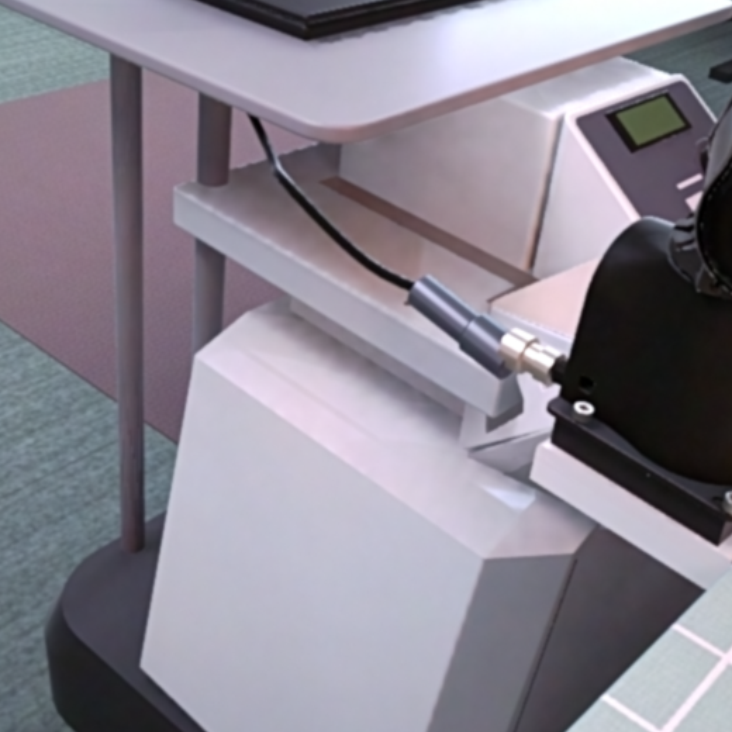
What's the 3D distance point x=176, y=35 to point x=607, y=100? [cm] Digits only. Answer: 30.0
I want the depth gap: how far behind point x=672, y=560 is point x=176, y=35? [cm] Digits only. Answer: 27.6
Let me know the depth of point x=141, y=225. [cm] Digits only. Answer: 98.1
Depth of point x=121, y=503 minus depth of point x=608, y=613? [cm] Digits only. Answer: 27.7
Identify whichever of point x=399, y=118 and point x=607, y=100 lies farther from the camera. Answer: point x=607, y=100
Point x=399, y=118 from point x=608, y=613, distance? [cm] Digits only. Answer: 46.2
